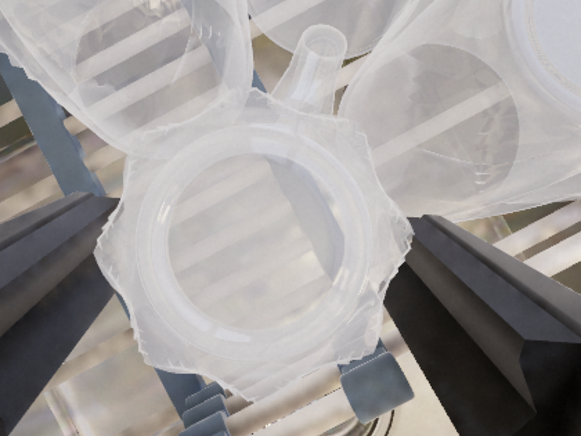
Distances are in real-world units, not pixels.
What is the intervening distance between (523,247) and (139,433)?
0.537ft

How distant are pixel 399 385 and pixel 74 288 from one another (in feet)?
0.25

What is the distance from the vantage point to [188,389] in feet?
0.52

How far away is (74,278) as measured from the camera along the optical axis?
0.259 ft

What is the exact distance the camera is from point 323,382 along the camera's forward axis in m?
0.12

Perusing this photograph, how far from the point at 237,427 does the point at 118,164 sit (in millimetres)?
222

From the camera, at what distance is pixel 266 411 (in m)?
0.12

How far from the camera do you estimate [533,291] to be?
64 mm

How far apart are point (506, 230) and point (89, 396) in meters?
0.31

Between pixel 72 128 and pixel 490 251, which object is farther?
pixel 72 128

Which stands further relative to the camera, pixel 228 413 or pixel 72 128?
pixel 72 128

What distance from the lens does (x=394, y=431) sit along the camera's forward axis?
29.8 cm

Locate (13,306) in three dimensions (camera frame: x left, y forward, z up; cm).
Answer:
(4.0, 5.3, -1.3)

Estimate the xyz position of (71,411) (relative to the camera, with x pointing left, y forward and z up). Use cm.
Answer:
(15.5, 26.5, -13.7)

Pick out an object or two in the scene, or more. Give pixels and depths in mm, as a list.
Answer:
- clear mug (208, 266): 76 mm

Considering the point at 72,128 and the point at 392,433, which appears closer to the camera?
the point at 72,128

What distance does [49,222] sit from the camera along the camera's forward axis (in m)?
0.07

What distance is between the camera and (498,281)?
69 mm
